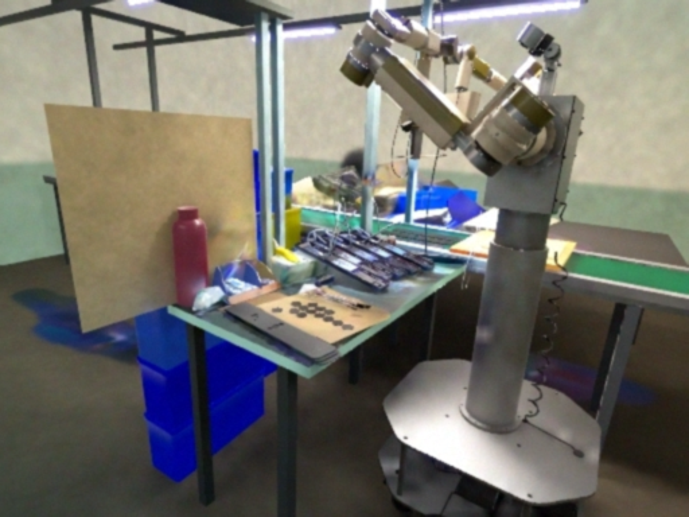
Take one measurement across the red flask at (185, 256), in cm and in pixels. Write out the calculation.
Real span ≈ 8.7 cm
Edge pixels: (173, 257), (206, 255)
Span in the image = sqrt((206 - 173)^2 + (257 - 255)^2) = 33 px
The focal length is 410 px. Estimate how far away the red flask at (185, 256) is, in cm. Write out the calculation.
Distance = focal length * real span / span in the image = 410 * 8.7 / 33 = 108.1 cm
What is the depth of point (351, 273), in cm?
135.3
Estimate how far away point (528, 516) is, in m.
1.032
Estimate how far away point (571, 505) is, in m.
1.169
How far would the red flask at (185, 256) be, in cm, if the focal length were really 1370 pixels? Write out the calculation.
Distance = focal length * real span / span in the image = 1370 * 8.7 / 33 = 361.2 cm
